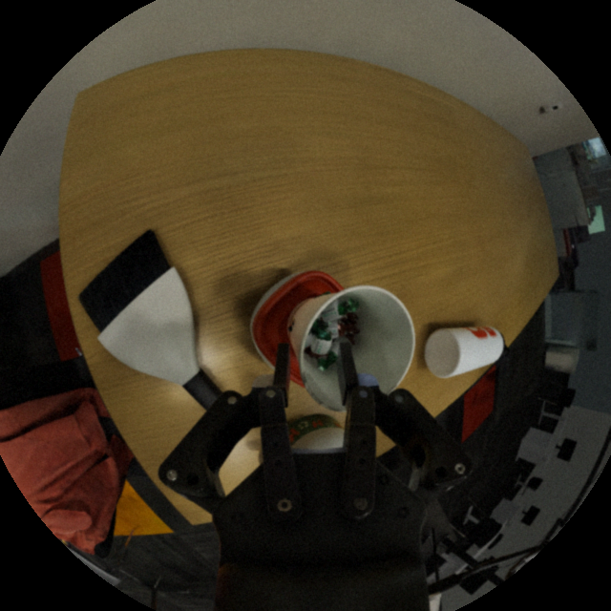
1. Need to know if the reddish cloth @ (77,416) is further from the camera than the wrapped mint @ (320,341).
Yes.
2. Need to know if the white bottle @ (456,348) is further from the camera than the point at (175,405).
Yes.
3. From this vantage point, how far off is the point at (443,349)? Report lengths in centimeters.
Approximately 36.4 cm.
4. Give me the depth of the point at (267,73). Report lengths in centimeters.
Approximately 28.9 cm.
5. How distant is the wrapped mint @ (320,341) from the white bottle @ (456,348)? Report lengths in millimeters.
Approximately 278 mm.
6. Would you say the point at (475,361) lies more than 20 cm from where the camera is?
Yes.
